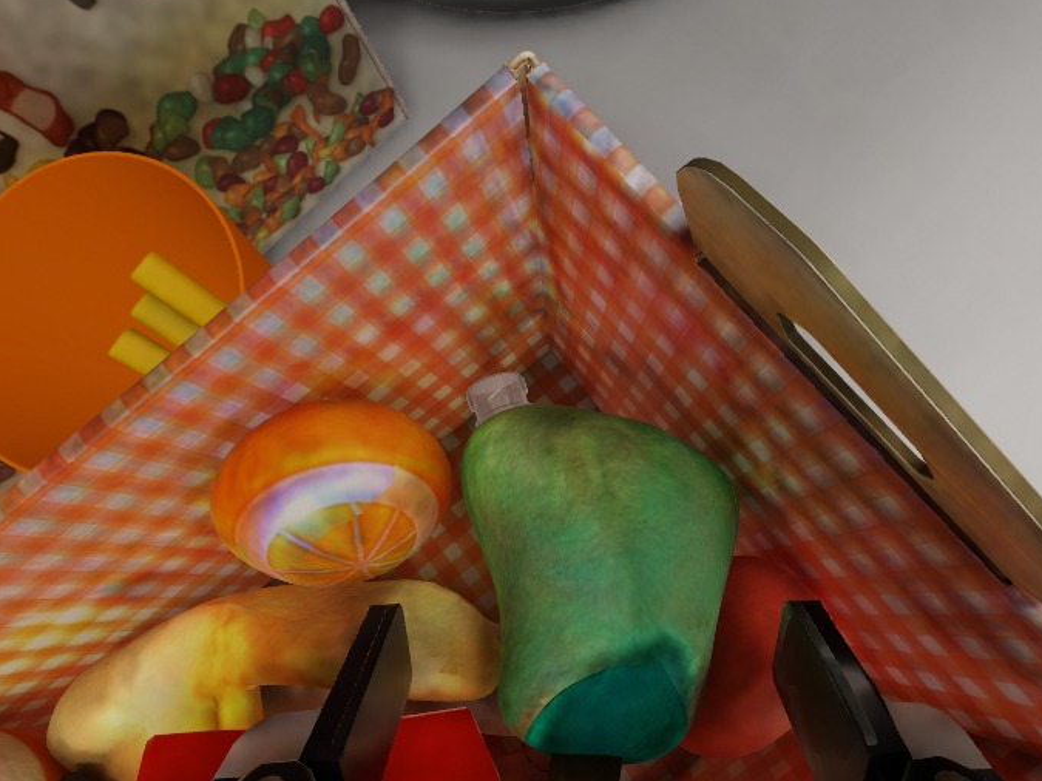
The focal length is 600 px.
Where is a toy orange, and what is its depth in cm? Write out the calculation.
Pixel: (277, 510)
Endpoints: (225, 545), (436, 440)
Size in the image = √((436 − 225)² + (545 − 440)²) = 236 px
Physical size ≈ 5.3 cm
Distance = focal length × physical size ÷ size in the image = 600 × 5.3 ÷ 236 = 13.5 cm
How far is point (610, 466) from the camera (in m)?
0.120
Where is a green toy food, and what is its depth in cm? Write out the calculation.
Pixel: (602, 544)
Endpoints: (501, 640), (720, 602)
Size in the image = √((720 − 501)² + (640 − 602)²) = 222 px
Physical size ≈ 4.7 cm
Distance = focal length × physical size ÷ size in the image = 600 × 4.7 ÷ 222 = 12.7 cm
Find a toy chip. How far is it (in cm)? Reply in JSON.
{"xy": [169, 281], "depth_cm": 17.6}
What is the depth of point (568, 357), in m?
0.193
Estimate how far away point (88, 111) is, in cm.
14.8
